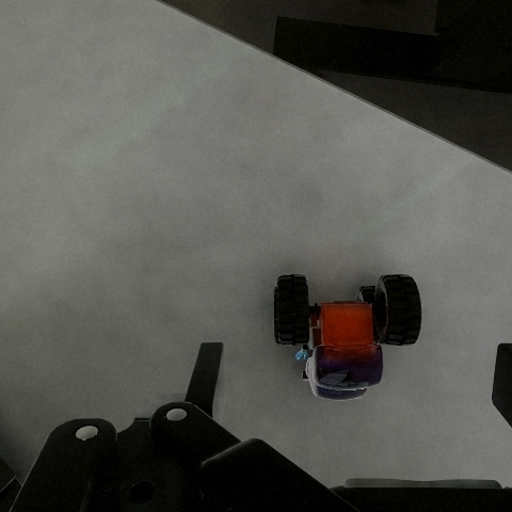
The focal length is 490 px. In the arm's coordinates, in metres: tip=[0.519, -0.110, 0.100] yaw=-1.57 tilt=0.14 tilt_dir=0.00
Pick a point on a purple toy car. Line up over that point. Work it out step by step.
Purple toy car: at (361, 320)
Where the gripper would land: (344, 338)
Gap right in the picture ~ 0.006 m
Gap up in the picture ~ 0.007 m
Picture right, in the arm's axes = (cos(yaw), sin(yaw)) = (cos(-1.57), sin(-1.57)) = (0.001, -1.000)
Picture up, in the arm's axes = (-sin(yaw), cos(yaw)) = (1.000, 0.001)
Move = gap right * picture right + gap up * picture up = 0.006 * (0.001, -1.000) + 0.007 * (1.000, 0.001) = (0.007, -0.006) m
New position = tip + move = (0.519, -0.110) + (0.007, -0.006) = (0.526, -0.116) m
Length of the move = sqrt(0.007**2 + (-0.006)**2) = 0.009 m
Lined up to begin with (within 0.02 m)? 0.009 < 0.02, so yes
